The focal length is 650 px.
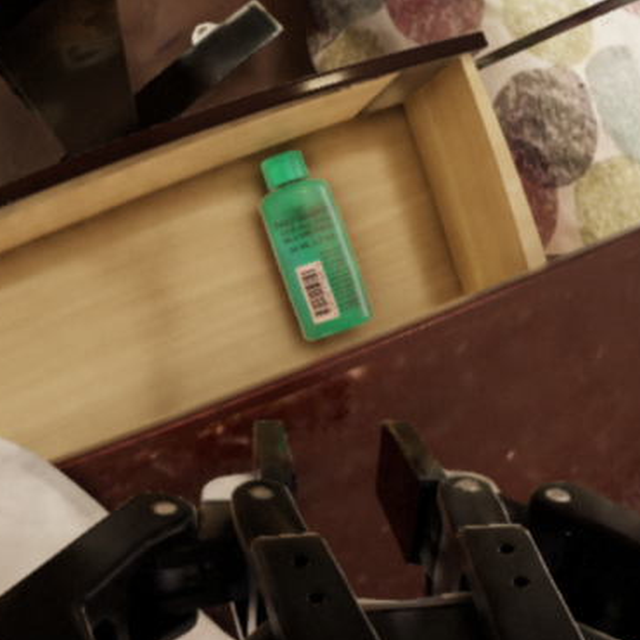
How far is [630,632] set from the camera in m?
0.11

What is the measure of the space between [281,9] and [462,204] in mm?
814

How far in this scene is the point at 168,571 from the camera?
112 millimetres

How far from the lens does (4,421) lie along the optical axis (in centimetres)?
32.3

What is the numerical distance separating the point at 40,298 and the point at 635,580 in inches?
12.19

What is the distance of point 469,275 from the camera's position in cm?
36.3

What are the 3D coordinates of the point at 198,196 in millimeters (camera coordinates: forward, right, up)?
(342, -65, 67)

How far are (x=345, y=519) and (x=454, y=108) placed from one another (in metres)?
0.21

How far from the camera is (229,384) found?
35.0cm

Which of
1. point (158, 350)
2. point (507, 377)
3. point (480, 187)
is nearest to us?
point (507, 377)

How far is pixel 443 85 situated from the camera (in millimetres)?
313

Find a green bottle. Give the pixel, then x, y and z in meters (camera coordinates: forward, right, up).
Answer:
[315, 258], at (0.333, -0.002, 0.031)

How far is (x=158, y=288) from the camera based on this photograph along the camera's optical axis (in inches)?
13.36

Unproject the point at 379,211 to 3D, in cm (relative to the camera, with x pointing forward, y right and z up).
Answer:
(36.5, 3.4, 6.1)

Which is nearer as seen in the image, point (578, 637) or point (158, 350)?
point (578, 637)

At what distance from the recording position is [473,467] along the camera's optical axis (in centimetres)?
23.8

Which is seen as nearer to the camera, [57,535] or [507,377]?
[57,535]

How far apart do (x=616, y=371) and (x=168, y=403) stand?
22.6 cm
